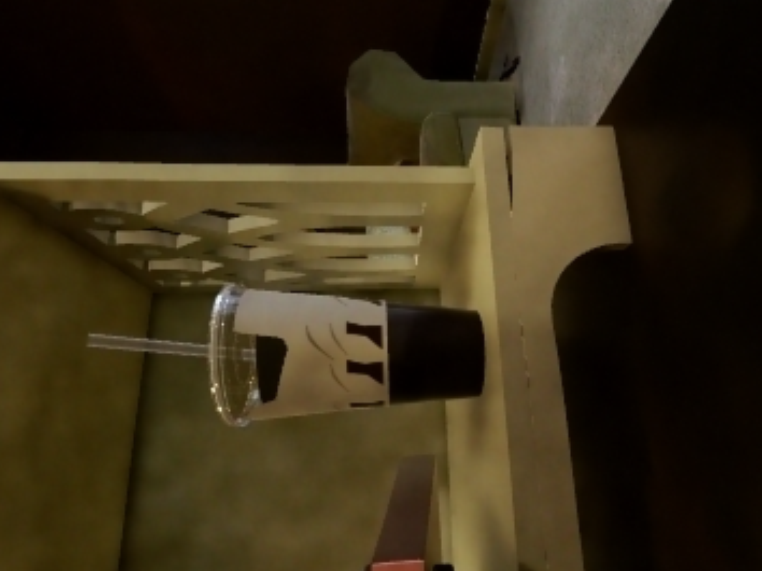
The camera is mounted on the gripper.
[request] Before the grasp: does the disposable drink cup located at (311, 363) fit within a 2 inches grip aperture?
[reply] Nope.
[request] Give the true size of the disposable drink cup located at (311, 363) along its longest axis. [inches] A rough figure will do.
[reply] 6 inches.
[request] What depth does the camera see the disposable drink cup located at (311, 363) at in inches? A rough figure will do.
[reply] 11 inches.
